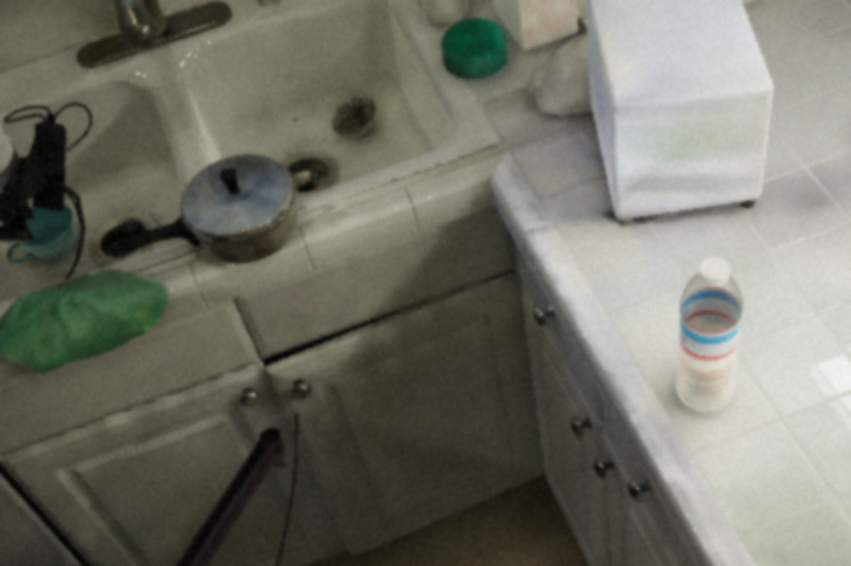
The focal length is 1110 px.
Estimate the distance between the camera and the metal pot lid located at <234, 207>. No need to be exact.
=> 1.5 meters
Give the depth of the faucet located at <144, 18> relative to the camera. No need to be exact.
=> 1.5 meters
